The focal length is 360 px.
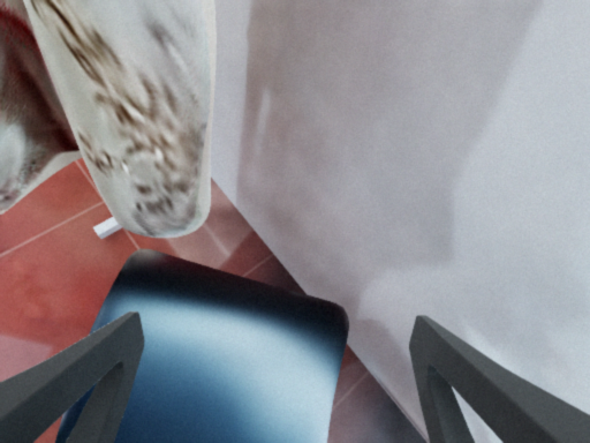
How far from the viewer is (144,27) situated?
0.858 ft

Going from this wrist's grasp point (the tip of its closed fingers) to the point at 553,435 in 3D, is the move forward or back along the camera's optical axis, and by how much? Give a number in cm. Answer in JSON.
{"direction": "back", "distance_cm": 5.7}

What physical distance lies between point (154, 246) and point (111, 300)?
0.433 m

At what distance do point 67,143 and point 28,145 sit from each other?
0.054m

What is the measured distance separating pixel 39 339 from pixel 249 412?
0.606 m

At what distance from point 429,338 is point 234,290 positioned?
1.764 ft

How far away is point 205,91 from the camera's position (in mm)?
337

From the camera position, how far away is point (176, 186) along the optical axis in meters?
0.430

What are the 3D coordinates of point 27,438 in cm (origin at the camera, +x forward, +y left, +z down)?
(6.6, 4.9, 4.0)

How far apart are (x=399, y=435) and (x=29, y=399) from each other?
3.337 feet

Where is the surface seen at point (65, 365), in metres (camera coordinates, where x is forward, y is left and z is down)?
(0.077, 0.050, 0.031)

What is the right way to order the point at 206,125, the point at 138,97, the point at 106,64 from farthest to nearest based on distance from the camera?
the point at 206,125
the point at 138,97
the point at 106,64

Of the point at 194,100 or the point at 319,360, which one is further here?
the point at 319,360

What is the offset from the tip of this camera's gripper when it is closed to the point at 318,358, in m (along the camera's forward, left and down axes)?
(0.469, -0.044, 0.188)

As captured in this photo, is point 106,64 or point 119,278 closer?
point 106,64

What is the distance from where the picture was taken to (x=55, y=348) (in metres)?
0.834

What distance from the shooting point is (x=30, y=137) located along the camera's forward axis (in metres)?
0.486

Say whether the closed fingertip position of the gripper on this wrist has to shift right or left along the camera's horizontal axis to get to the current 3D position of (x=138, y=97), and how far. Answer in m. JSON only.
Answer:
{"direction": "left", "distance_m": 0.137}

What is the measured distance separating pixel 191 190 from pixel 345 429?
2.431 feet

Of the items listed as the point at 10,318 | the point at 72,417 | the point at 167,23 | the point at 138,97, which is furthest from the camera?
the point at 10,318

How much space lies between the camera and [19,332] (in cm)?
83.4

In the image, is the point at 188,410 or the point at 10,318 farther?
the point at 10,318

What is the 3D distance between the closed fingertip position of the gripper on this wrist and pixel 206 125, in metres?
0.310

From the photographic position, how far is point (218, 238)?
1020mm

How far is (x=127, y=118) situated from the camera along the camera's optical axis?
0.353 m

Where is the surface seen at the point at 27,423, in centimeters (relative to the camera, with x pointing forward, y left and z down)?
(6.6, 4.9, 3.7)

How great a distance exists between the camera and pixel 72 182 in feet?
3.303
